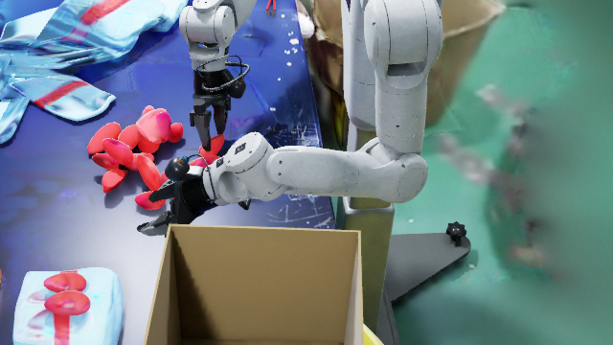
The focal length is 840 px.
From where the picture was taken, the light blue flat packet at (x=85, y=99) is about 1.98 m away.
The distance between the lens and the surface at (x=450, y=288) is 2.60 m.
Relative to the camera, the surface at (x=427, y=103) sits at a depth of 3.27 m.
Measured from the camera, the surface at (x=548, y=234) is 2.79 m away.
Measured from the camera, the surface at (x=237, y=20) is 1.80 m away.
Checking the surface at (x=554, y=317) against the surface at (x=289, y=247), the farther from the camera turns out to be the surface at (x=554, y=317).
From the lens, the surface at (x=531, y=148) is about 3.10 m away.
Taking depth into account, the surface at (x=237, y=20) and the surface at (x=450, y=288) are 1.21 m apart.
